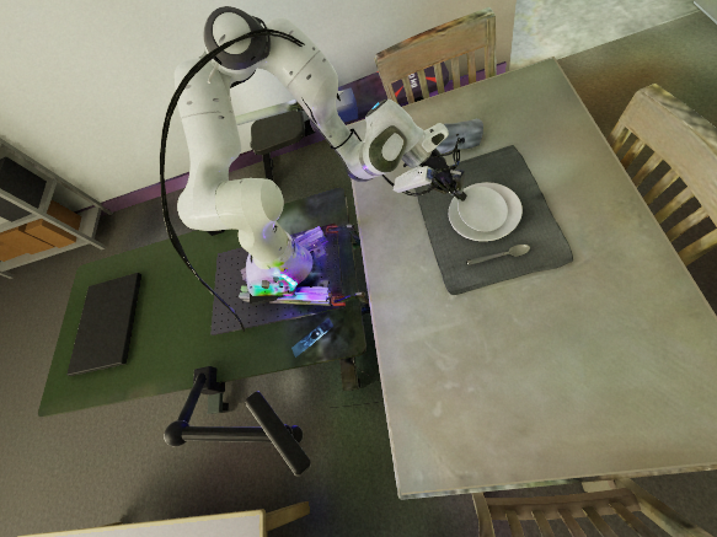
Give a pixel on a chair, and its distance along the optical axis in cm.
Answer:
[699, 160], 87.2 cm

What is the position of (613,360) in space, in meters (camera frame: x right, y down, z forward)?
(0.567, 0.206, 0.827)

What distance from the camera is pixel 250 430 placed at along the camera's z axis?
759mm

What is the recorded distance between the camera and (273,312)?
3.720 feet

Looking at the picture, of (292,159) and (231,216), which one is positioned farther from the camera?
(292,159)

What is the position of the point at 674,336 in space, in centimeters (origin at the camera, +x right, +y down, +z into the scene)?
(69.2, 14.8, 81.6)

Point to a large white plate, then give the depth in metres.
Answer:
(517, 204), 1.024 metres

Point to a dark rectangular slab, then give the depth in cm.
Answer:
(117, 315), 129.9 cm

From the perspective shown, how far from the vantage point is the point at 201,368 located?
109.8 cm

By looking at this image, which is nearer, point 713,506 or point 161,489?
point 713,506

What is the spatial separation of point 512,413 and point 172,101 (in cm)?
93.6

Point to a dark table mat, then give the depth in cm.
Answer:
(528,231), 100.3 cm

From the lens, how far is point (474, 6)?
1.864m

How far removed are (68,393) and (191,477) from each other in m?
0.791

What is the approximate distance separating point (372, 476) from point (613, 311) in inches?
45.60

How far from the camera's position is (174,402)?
1.939 metres

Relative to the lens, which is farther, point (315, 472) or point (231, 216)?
point (315, 472)

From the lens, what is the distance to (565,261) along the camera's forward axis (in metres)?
0.942

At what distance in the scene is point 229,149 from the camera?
2.490 feet

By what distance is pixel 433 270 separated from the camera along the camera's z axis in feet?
3.390

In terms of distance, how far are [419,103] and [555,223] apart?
0.657 meters

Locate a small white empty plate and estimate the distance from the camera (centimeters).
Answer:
(488,204), 104.3 centimeters
